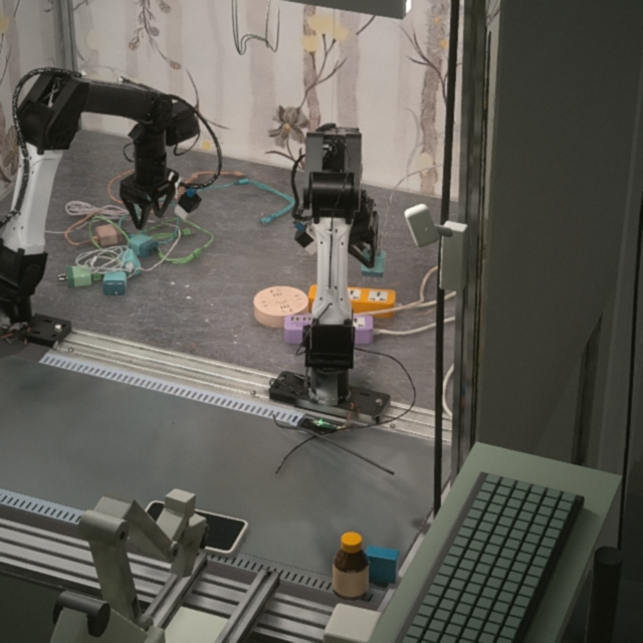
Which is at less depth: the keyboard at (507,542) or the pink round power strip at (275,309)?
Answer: keyboard
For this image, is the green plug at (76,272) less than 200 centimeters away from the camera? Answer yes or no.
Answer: no
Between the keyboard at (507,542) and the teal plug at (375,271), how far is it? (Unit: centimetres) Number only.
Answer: 114
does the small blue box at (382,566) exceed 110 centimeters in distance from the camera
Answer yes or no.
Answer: yes
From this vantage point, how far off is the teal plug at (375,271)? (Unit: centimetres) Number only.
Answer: 326
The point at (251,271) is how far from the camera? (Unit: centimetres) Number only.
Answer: 343
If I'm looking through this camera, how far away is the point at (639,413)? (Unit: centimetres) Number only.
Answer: 289
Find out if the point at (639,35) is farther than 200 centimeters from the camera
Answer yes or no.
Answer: yes
